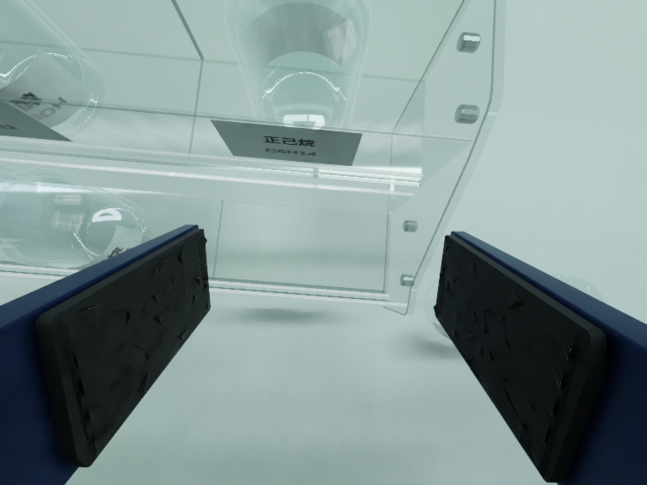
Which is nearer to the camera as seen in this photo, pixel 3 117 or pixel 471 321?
pixel 471 321

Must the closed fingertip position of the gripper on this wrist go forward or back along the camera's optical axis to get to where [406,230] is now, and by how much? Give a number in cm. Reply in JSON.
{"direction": "forward", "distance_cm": 6.8}

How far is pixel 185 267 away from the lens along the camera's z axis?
0.248ft

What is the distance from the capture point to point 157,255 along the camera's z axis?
0.210 ft

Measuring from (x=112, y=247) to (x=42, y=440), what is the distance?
0.136m

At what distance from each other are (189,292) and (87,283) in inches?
1.22

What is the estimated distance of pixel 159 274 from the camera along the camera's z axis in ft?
0.211

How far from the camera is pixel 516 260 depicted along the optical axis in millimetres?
63

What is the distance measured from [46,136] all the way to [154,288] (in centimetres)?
10.3

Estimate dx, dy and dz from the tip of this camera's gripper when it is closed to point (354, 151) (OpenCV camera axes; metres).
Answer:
(0.011, -0.041, 0.019)

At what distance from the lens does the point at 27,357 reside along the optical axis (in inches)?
1.51

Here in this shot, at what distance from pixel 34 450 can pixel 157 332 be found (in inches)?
1.03

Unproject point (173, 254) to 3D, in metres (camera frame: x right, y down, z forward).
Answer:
(-0.034, 0.003, 0.069)

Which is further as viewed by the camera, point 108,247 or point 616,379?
point 108,247

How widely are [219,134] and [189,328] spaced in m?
0.064

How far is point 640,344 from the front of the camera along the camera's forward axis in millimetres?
35

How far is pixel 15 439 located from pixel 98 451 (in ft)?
0.045

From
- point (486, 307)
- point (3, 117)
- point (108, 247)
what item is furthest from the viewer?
point (108, 247)

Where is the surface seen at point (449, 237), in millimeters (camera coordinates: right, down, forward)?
(34, -1, 84)

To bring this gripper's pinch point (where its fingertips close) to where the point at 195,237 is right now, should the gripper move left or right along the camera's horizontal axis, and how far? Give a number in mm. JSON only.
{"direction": "left", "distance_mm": 33}

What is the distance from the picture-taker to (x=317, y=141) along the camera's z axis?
0.104 meters

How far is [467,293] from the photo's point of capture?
71 millimetres

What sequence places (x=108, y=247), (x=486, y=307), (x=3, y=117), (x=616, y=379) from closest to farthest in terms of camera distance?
(x=616, y=379) < (x=486, y=307) < (x=3, y=117) < (x=108, y=247)

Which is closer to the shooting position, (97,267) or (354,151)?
(97,267)

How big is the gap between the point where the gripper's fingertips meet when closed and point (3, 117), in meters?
0.120

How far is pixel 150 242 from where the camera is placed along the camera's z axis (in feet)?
0.230

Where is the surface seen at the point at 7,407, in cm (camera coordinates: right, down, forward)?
(-3.7, 1.9, 3.6)
